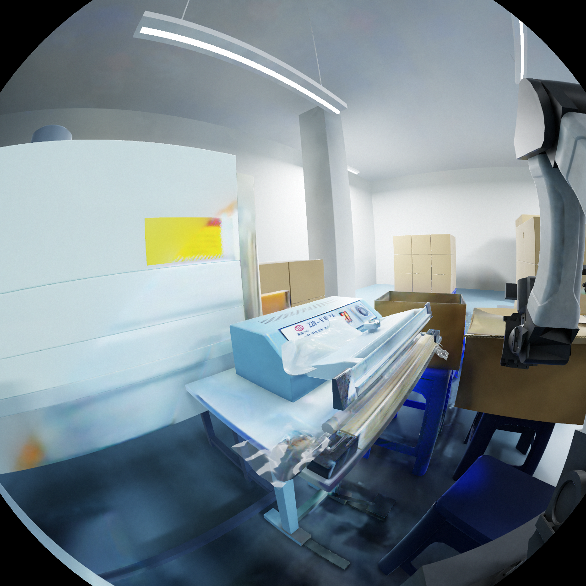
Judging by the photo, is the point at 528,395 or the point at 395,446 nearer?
the point at 528,395

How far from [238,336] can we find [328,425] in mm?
229

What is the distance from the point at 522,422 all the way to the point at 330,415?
0.802 metres

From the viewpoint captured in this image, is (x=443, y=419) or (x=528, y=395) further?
(x=443, y=419)

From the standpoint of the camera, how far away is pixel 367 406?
0.293 meters

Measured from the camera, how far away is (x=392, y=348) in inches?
13.32

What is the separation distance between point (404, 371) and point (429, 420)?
0.571 meters

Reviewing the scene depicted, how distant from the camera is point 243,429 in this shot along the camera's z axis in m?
0.290

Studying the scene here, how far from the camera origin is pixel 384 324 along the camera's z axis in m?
0.455

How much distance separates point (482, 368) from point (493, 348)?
0.236 feet

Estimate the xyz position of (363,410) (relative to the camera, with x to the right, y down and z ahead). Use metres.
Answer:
(0.093, 0.154, 0.286)

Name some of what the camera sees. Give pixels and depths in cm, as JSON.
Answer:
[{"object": "blue plastic stool", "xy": [436, 396], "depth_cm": 70.3}]

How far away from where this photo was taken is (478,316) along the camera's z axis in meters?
0.721

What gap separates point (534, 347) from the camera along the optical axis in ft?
0.607

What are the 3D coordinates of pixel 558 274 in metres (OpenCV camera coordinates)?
(0.269, -0.018, 0.142)

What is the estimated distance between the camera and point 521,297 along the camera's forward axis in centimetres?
25.3

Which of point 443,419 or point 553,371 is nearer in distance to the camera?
point 553,371

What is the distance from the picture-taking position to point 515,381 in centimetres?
46.8
